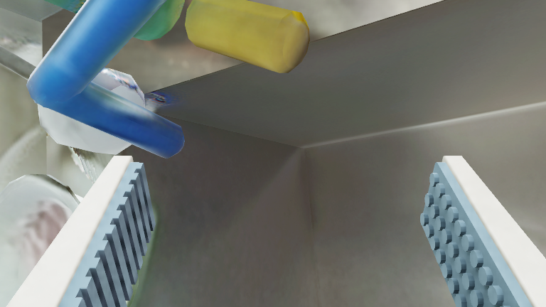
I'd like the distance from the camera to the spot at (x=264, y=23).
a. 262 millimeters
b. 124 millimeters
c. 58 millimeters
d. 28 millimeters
a
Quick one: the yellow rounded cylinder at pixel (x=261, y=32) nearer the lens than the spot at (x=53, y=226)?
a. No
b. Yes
b
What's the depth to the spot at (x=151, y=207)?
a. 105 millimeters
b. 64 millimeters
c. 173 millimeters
a
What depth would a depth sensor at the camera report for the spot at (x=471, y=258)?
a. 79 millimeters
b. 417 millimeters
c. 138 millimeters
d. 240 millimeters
a
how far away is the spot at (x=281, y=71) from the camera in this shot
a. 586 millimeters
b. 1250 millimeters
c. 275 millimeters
c
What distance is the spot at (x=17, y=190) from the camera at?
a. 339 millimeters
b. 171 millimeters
a
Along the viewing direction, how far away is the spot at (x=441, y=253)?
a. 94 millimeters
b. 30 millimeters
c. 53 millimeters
a
